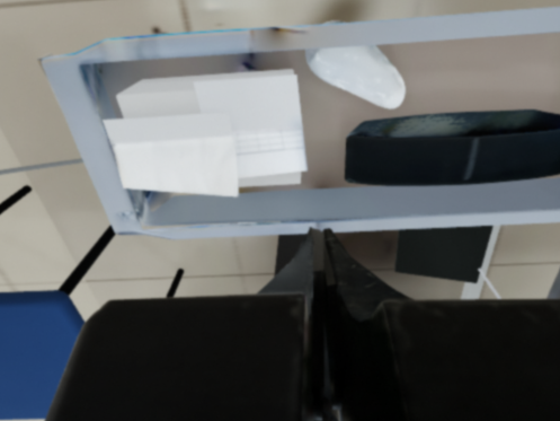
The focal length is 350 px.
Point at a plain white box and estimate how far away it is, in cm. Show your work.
Pixel: (170, 156)
Endpoints: (116, 161), (235, 153)
Size in the image = √((235 - 116)² + (161 - 153)²) = 119 px
Actual size ≈ 6.9 cm
Distance = focal length · actual size / size in the image = 350 · 6.9 / 119 = 20.3 cm
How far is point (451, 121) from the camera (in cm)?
21.7
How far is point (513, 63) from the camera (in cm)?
20.8
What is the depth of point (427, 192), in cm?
24.4
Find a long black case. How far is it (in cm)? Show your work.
Pixel: (437, 151)
Endpoints: (467, 111), (470, 184)
Size in the image = √((470 - 467)² + (184 - 111)²) = 73 px
Actual size ≈ 4.7 cm
Distance = focal length · actual size / size in the image = 350 · 4.7 / 73 = 22.5 cm
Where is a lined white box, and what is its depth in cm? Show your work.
Pixel: (254, 106)
Endpoints: (245, 78), (255, 175)
Size in the image = √((255 - 245)² + (175 - 78)²) = 98 px
Actual size ≈ 5.6 cm
Distance = focal length · actual size / size in the image = 350 · 5.6 / 98 = 20.0 cm
